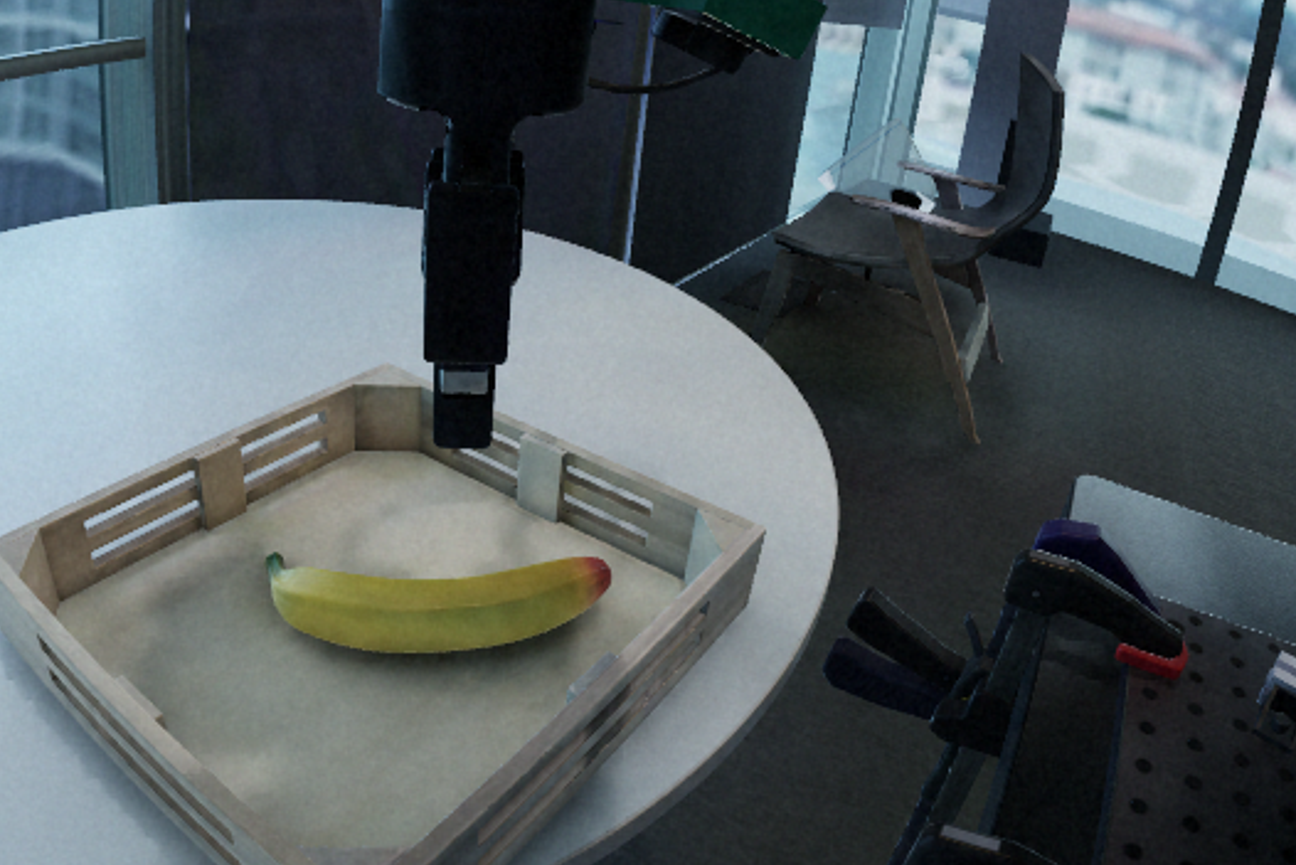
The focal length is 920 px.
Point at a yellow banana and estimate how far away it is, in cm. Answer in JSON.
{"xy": [392, 617], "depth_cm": 41.8}
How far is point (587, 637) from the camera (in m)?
0.464
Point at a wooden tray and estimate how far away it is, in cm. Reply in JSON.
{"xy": [412, 757], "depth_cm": 37.9}
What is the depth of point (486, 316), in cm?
28.3
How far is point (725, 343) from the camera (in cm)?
83.6
